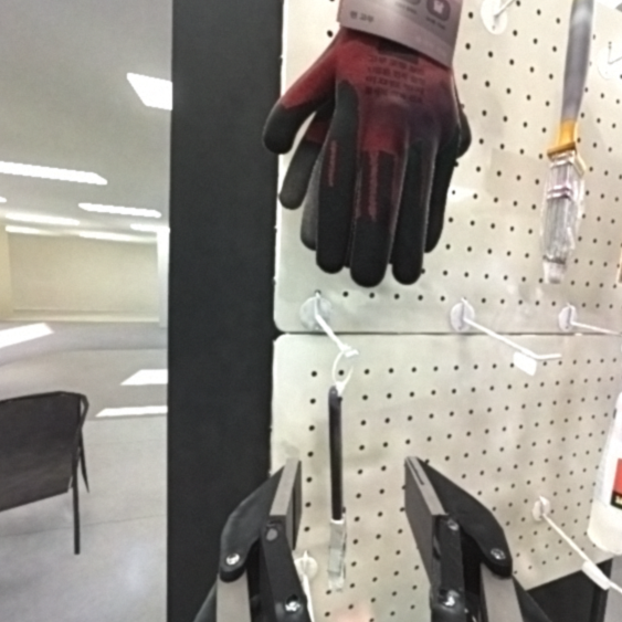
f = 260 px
Prompt: is point (x=382, y=53) further away than 2.8in from cam
Response: yes

Prompt: Tell me how far into the scene point (x=356, y=306) sits, measured from the camera. Roughly is fine.
Response: 10in

Prompt: camera to point (x=303, y=385) distance pls
Roughly is fine.
Response: 10in

Prompt: How far off is point (x=572, y=434) from whoever took this picture? Roughly is fine.
Response: 14in

